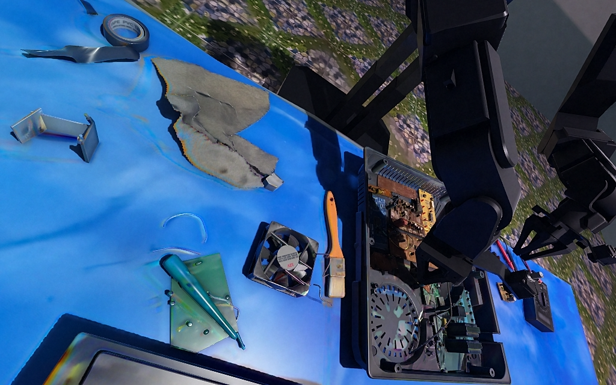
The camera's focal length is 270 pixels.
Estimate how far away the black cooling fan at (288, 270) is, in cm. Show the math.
Actual size ~ 8.3 cm
Opposite edges: (280, 291), (303, 234)
Apparent size = sqrt((303 - 280)**2 + (291 - 234)**2) = 61 px
Distance from the camera = focal length * actual size / apparent size = 270 * 8.3 / 61 = 36.7 cm
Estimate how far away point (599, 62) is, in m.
0.614
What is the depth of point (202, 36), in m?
1.449
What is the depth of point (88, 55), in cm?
36.3
